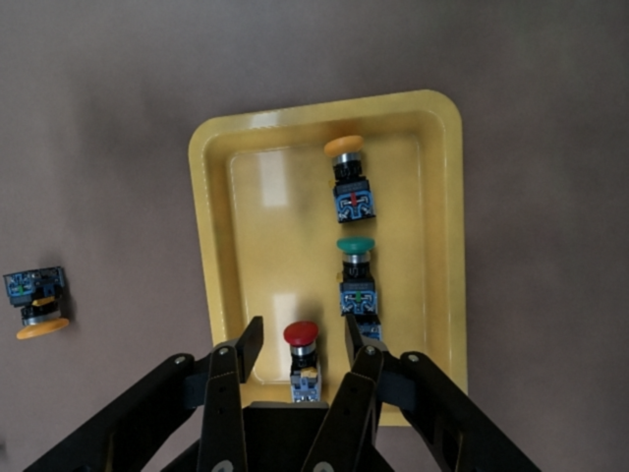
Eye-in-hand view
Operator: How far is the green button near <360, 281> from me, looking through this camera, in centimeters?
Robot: approx. 20.0 cm
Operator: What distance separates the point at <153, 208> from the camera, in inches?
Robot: approx. 9.7 in
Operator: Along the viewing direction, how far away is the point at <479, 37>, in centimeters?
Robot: approx. 20.3 cm
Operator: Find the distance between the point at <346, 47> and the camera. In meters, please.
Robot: approx. 0.213 m
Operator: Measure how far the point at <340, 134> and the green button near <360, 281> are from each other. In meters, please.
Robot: approx. 0.151 m
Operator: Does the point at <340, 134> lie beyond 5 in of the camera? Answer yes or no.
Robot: yes
